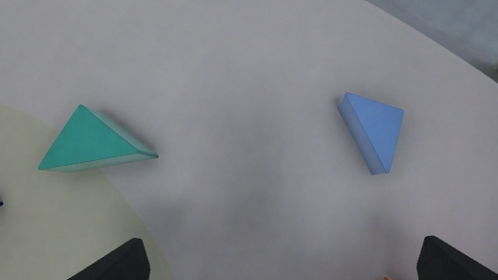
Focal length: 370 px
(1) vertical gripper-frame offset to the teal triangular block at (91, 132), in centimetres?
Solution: 1.3 cm up.
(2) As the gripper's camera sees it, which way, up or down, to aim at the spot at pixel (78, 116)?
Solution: Up.
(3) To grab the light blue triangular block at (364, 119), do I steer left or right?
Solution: Right.
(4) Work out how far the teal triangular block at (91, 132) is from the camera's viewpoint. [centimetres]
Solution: 15.4 cm.
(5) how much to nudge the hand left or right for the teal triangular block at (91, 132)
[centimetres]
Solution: 8.6 cm to the left.
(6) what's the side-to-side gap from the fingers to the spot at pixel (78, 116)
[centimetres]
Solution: 9.4 cm to the left.
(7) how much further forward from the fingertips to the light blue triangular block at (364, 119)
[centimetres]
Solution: 6.0 cm.
